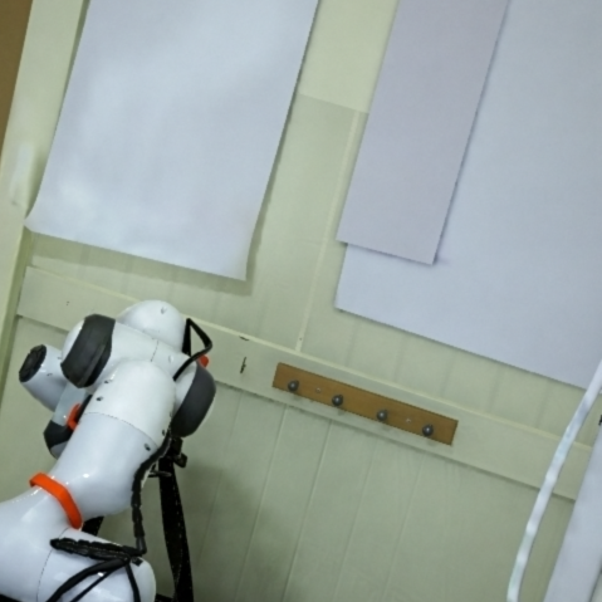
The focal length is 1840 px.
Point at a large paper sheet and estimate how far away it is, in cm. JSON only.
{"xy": [125, 176], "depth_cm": 310.4}
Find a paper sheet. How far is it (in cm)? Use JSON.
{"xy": [458, 60], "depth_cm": 293.8}
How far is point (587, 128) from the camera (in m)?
2.906
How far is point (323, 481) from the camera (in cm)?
318.7
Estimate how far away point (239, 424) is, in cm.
321.1
